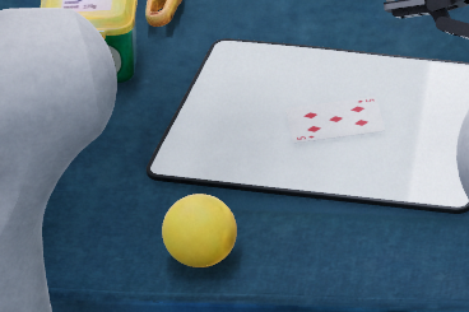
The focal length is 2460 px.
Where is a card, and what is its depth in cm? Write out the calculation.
Position in the image: (302, 124)
Edge pixels: (289, 125), (380, 113)
Span in pixels = √((380 - 289)² + (125 - 113)²) = 92 px
Physical span ≈ 8.5 cm
Depth = focal length × physical span / span in pixels = 2460 × 8.5 / 92 = 227.3 cm
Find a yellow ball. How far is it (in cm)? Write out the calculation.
Position in the image: (205, 238)
Edge pixels: (173, 204), (225, 256)
Span in pixels = √((225 - 173)² + (256 - 204)²) = 74 px
Physical span ≈ 6.3 cm
Depth = focal length × physical span / span in pixels = 2460 × 6.3 / 74 = 209.4 cm
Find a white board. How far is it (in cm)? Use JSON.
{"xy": [210, 148], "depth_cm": 224.0}
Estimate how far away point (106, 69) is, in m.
1.725
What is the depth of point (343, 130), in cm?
224.9
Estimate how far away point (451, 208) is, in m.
2.154
